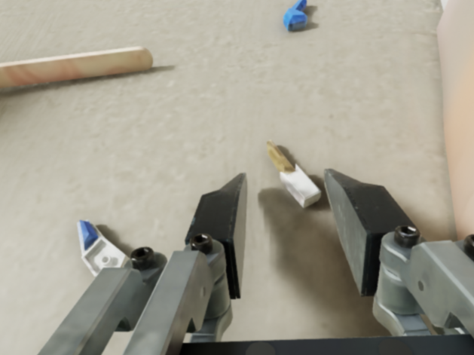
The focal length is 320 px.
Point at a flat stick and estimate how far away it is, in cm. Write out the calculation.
Position in the image: (142, 61)
Opposite edges: (52, 56), (55, 81)
Apparent size = sqrt((55 - 52)^2 + (81 - 56)^2) = 25 px
Actual size ≈ 1.5 cm
Distance from the camera = focal length * actual size / apparent size = 320 * 1.5 / 25 = 19.2 cm
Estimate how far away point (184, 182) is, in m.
0.150
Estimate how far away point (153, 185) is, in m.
0.151
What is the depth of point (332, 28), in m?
0.205
